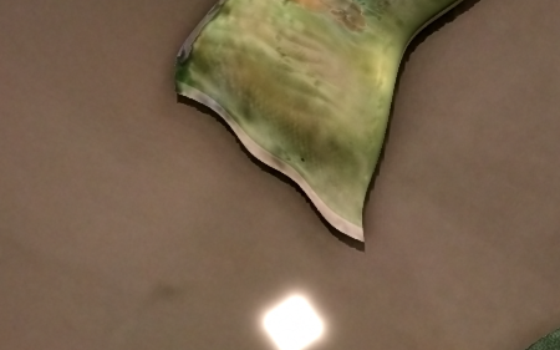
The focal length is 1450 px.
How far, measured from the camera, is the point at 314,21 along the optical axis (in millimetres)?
857

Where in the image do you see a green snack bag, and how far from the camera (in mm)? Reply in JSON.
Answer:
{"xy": [329, 102], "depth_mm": 850}

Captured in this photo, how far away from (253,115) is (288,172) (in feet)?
0.135

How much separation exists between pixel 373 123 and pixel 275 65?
6.8cm

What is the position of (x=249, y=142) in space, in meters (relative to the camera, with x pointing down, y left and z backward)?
(-0.019, 0.018, -0.861)

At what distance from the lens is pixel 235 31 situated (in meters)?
0.865

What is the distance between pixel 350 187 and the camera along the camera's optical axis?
33.38 inches

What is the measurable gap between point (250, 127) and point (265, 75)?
0.033m

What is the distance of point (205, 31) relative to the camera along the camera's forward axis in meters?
0.872

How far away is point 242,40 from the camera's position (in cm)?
86.2

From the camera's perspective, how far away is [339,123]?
2.783 feet

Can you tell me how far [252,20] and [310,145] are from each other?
82mm

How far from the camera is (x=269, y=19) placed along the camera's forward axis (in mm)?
860

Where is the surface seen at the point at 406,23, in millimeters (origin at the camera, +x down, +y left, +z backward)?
(-90, -75, -862)

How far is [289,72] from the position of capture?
0.855m
